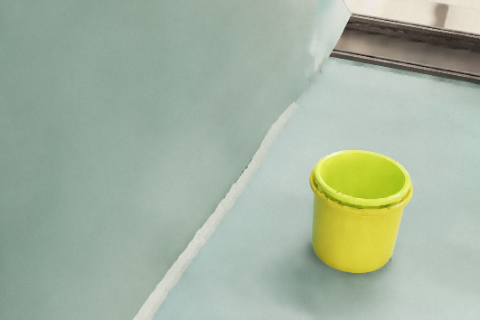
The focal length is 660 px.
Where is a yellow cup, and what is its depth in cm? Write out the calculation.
Pixel: (352, 249)
Endpoints: (312, 216), (398, 229)
Size in pixels = √((398 - 312)² + (229 - 216)²) = 87 px
Physical size ≈ 7.1 cm
Depth = focal length × physical size / size in pixels = 660 × 7.1 / 87 = 53.9 cm
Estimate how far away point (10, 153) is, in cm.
38.4
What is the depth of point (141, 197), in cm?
52.8
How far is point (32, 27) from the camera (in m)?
0.387
